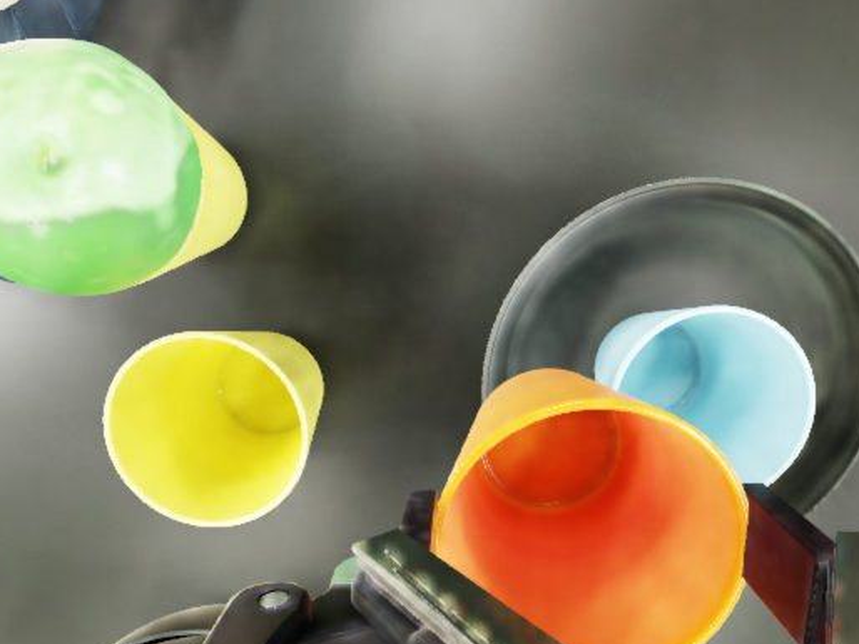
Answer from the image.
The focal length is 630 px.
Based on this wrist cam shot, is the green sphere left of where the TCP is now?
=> yep
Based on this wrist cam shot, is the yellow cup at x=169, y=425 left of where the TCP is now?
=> yep
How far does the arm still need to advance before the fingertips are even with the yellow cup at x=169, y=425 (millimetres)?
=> 112 mm
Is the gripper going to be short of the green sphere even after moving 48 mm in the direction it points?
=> nope
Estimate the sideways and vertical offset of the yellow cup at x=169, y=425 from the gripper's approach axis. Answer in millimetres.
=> left by 159 mm / down by 13 mm
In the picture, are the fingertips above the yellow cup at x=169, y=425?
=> nope
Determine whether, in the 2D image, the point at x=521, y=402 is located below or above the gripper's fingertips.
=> above
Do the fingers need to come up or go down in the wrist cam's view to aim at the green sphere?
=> up
